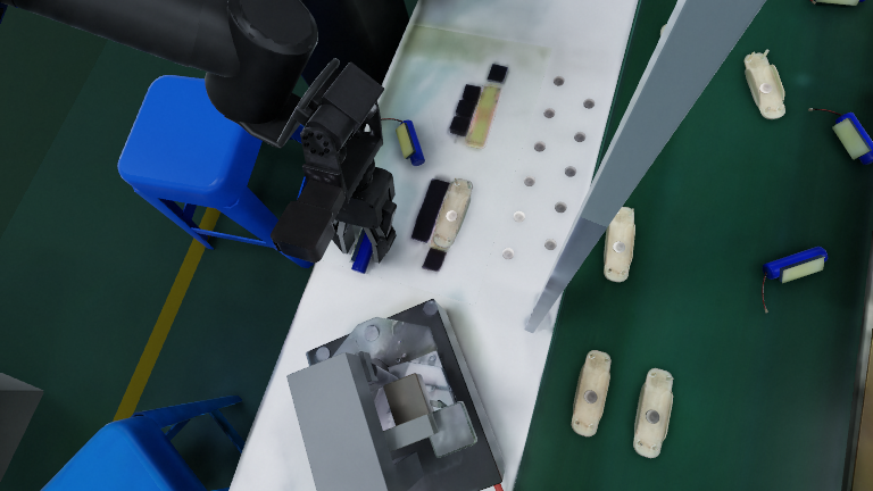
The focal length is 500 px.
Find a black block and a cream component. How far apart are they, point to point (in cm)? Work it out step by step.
Black block: at (435, 186), depth ≈ 67.9 cm
Cream component: at (771, 103), depth ≈ 64.9 cm
Offset across the image ≈ 45.0 cm
Depth offset = 67.9 − 64.9 = 3.0 cm
Straight-line distance = √(offset across the image² + depth offset²) = √(45.0² + 3.0²) = 45.1 cm
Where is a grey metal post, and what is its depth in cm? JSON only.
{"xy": [664, 80], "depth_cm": 11.4}
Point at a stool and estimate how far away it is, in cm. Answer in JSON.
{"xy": [180, 166], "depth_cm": 106.9}
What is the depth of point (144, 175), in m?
1.077
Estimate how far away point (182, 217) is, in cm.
136.4
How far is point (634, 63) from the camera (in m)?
0.699
